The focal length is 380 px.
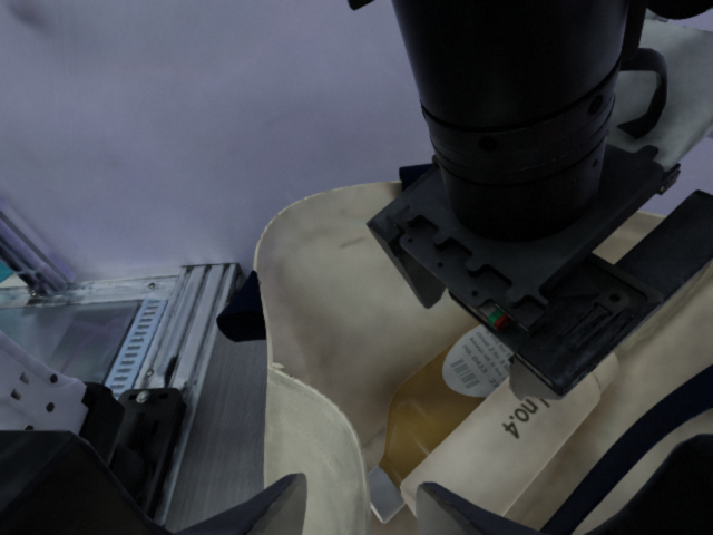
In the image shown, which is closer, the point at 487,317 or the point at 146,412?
the point at 487,317

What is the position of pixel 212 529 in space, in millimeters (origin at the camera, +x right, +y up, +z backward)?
(-26, -46, -68)

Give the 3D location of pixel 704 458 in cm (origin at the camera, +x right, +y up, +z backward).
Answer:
(2.5, -1.4, -2.7)

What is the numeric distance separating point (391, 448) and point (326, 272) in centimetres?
16.6

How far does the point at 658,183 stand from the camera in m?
0.143

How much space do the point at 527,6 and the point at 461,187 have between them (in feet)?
0.207

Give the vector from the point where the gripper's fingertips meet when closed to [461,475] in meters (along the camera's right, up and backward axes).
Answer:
(0.067, -0.072, -0.131)

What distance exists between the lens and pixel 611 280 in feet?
0.477

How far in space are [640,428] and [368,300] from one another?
0.680ft

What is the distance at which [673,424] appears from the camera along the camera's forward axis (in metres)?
0.190

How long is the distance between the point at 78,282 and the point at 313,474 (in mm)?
591

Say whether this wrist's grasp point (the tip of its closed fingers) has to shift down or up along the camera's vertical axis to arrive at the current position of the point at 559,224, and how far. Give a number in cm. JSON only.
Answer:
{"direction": "up", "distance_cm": 8.1}

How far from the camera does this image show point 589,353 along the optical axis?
135mm

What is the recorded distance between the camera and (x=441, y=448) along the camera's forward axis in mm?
277

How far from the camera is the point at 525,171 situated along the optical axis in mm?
116

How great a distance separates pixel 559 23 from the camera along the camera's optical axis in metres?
0.082

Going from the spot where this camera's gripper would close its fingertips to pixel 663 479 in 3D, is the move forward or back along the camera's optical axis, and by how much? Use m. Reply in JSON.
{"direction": "back", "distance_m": 0.091}

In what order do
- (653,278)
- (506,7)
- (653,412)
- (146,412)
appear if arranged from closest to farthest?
(506,7), (653,278), (653,412), (146,412)

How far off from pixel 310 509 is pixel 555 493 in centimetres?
22.2

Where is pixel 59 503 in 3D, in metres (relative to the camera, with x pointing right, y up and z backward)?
(-0.020, -0.016, -0.026)

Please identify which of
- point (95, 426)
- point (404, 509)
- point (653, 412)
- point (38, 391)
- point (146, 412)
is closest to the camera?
point (653, 412)

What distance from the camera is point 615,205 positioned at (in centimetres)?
14.0

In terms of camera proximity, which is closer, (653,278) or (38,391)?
(653,278)

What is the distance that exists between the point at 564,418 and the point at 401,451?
13.4cm

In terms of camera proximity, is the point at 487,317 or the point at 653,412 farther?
the point at 653,412

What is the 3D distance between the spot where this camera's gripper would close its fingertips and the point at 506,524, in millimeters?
55

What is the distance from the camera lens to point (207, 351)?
49.6 cm
